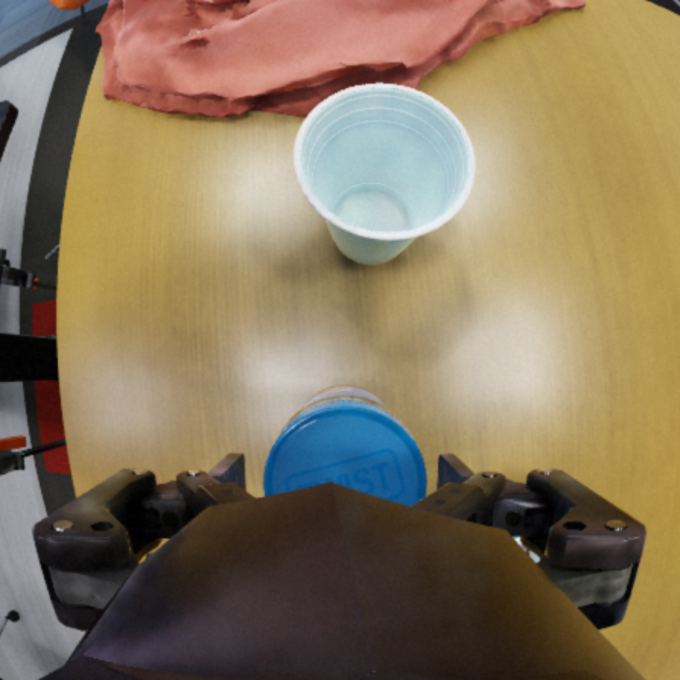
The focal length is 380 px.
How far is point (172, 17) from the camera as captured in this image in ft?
0.890

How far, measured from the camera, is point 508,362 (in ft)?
0.944

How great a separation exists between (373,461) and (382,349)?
141 millimetres

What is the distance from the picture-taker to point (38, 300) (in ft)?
3.446

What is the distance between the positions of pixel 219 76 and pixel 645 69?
54.5 cm

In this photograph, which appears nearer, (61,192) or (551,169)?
(551,169)

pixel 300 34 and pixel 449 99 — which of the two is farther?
pixel 449 99

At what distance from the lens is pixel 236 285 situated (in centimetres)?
29.5

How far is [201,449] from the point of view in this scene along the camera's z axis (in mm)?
288

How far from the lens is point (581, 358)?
0.941 ft

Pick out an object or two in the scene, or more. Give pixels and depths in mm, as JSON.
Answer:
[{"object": "salmon-pink cloth", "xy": [162, 20], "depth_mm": 269}, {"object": "teal cup", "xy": [365, 148], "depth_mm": 236}]

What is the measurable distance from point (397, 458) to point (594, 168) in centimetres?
34.9

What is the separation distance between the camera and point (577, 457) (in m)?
0.282

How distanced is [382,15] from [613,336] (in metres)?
0.359

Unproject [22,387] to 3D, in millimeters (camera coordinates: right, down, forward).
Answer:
(-1139, 187, 1034)

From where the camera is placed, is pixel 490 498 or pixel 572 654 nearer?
pixel 572 654

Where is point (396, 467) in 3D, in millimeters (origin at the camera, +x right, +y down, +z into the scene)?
(24, 55, 157)

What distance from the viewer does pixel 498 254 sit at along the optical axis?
0.962ft
